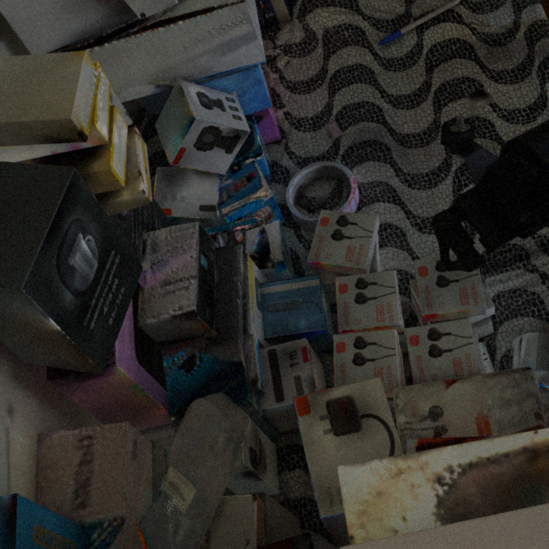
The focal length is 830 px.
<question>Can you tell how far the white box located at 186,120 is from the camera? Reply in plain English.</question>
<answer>Seen from the camera, the white box located at 186,120 lies at a depth of 1051 mm.</answer>
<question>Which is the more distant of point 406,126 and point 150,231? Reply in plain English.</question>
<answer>For point 406,126 versus point 150,231, the deeper object is point 406,126.</answer>
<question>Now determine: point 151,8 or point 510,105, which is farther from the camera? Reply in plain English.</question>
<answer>In this photo, of point 151,8 and point 510,105, the more distant one is point 510,105.</answer>
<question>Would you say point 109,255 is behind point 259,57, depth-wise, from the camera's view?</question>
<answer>No.</answer>
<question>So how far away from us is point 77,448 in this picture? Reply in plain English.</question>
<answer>Point 77,448 appears at a camera distance of 834 mm.</answer>
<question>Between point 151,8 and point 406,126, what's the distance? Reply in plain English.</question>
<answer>The direct distance between point 151,8 and point 406,126 works out to 419 mm.</answer>
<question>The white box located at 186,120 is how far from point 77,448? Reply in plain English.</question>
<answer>The distance separating point 77,448 and the white box located at 186,120 is roughly 439 mm.</answer>
